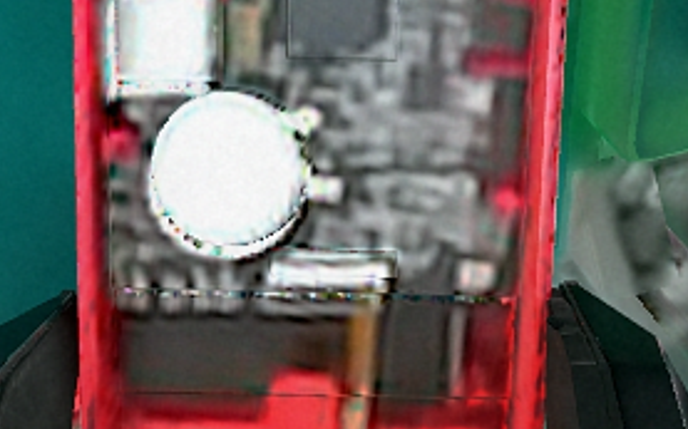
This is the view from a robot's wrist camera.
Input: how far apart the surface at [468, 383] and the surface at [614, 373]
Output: roughly 0.036 m
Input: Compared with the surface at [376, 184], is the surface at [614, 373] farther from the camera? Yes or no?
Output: no
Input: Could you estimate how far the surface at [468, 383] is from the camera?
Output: roughly 0.150 m
